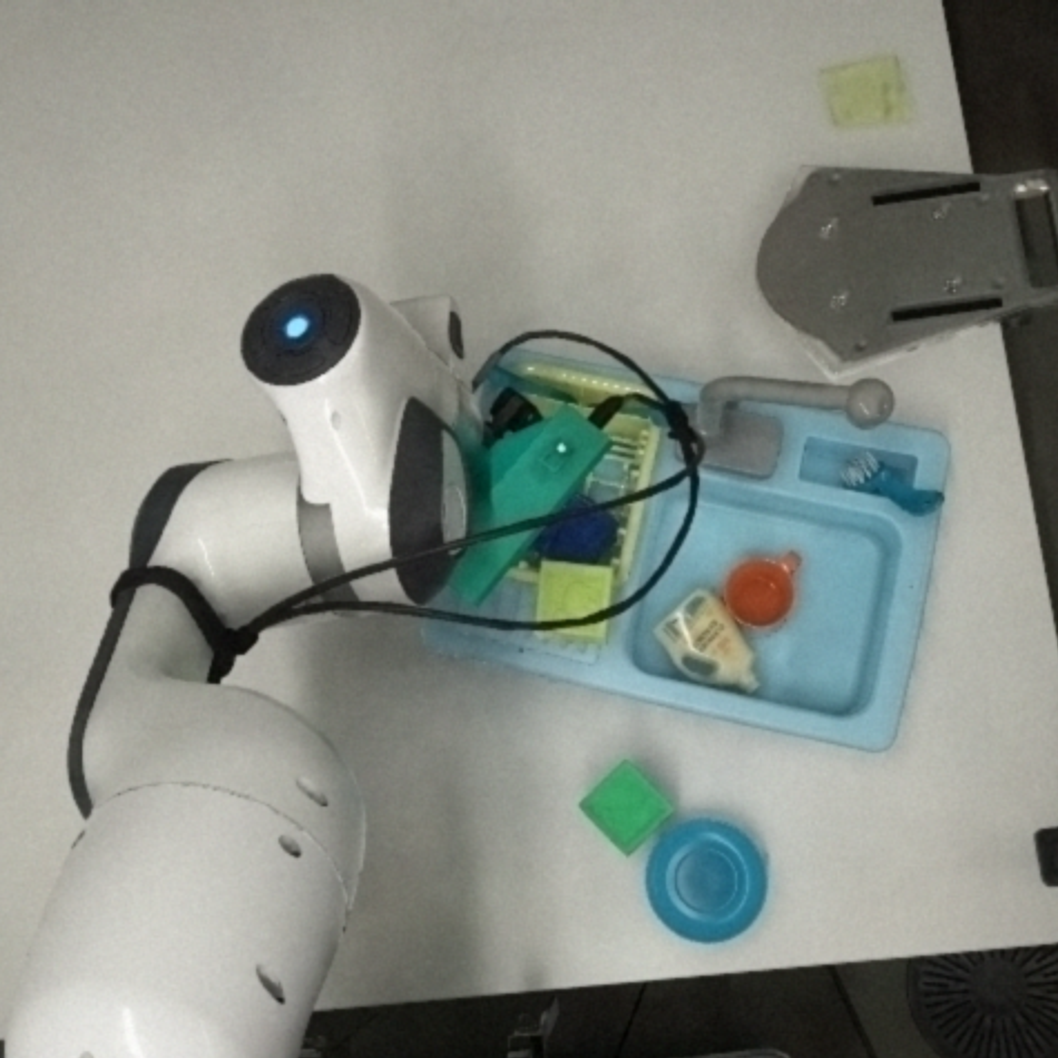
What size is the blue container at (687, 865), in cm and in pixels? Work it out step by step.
Actual span ≈ 9.9 cm
Edge pixels: (707, 818), (707, 943)
Span in the image = 943 − 818 = 125 px
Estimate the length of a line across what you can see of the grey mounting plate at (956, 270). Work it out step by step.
Actual span ≈ 16.7 cm
Edge pixels: (896, 169), (933, 345)
Span in the image = √((933 − 896)² + (345 − 169)²) = 180 px
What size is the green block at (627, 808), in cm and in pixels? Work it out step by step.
Actual span ≈ 5.5 cm
Edge pixels: (600, 781), (651, 832)
Span in the image = √((651 − 600)² + (832 − 781)²) = 72 px
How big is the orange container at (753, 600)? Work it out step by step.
Actual span ≈ 5.9 cm
Edge pixels: (723, 600), (794, 586)
Span in the image = √((794 − 723)² + (600 − 586)²) = 72 px
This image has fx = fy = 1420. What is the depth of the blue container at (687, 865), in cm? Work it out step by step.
Depth = focal length × actual span / span in the image = 1420 × 9.9 / 125 = 112.5 cm
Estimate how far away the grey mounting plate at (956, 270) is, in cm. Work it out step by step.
Depth = focal length × actual span / span in the image = 1420 × 16.7 / 180 = 131.7 cm
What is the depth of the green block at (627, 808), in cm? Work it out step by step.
Depth = focal length × actual span / span in the image = 1420 × 5.5 / 72 = 108.5 cm
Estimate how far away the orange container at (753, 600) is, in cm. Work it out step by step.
Depth = focal length × actual span / span in the image = 1420 × 5.9 / 72 = 116.4 cm
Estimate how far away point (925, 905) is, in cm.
117.5
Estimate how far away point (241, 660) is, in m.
1.274
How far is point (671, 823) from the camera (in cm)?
120.9
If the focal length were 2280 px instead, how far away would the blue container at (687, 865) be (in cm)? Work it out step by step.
Depth = focal length × actual span / span in the image = 2280 × 9.9 / 125 = 180.6 cm
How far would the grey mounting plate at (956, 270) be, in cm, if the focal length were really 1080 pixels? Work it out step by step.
Depth = focal length × actual span / span in the image = 1080 × 16.7 / 180 = 100.2 cm
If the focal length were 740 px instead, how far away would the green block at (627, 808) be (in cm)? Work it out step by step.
Depth = focal length × actual span / span in the image = 740 × 5.5 / 72 = 56.5 cm
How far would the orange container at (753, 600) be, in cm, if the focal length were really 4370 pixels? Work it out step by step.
Depth = focal length × actual span / span in the image = 4370 × 5.9 / 72 = 358.1 cm
